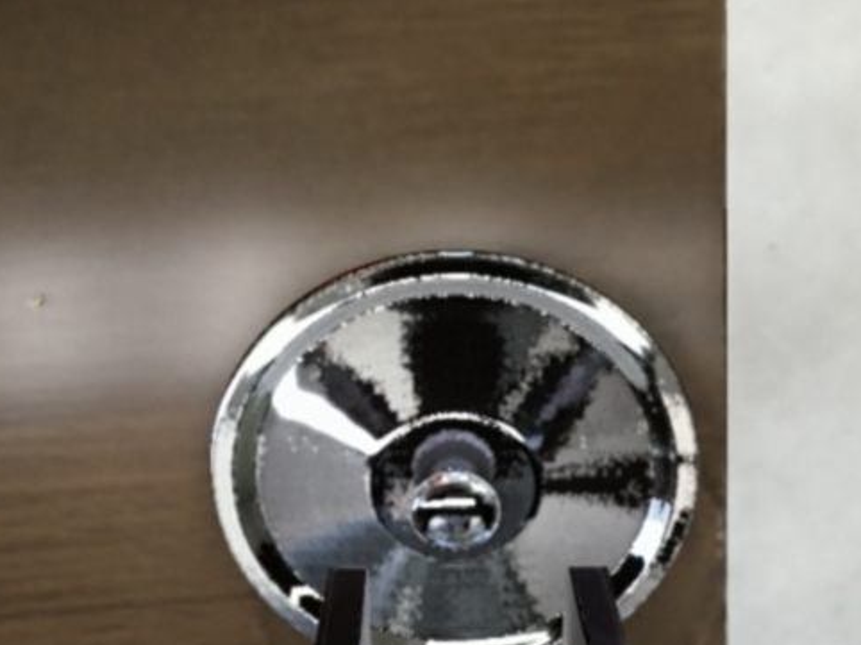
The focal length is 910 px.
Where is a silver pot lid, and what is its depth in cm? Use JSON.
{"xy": [449, 469], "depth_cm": 18.0}
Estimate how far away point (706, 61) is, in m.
0.154
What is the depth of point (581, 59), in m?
0.154
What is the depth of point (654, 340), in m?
0.171
